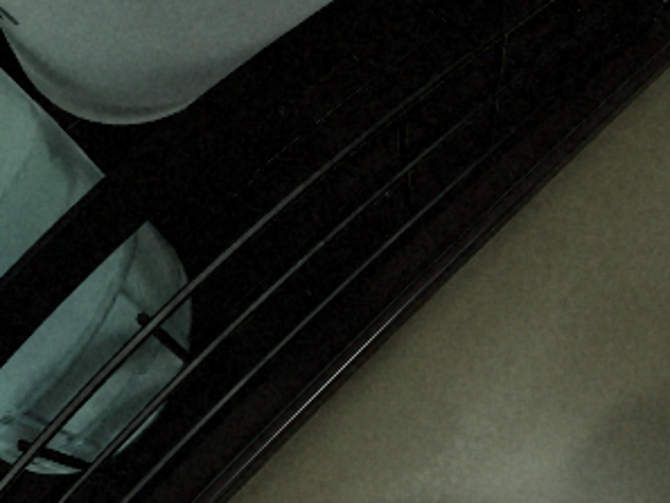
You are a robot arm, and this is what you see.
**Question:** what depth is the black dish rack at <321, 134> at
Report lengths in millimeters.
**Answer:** 238 mm

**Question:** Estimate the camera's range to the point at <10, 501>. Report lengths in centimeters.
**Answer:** 19.0 cm

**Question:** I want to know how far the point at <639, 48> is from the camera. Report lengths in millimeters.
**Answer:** 241 mm

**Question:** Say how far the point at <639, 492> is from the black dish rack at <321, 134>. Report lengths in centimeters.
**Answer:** 16.9 cm

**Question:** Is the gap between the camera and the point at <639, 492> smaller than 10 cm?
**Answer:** no

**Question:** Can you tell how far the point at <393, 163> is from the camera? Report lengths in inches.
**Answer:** 8.3 in

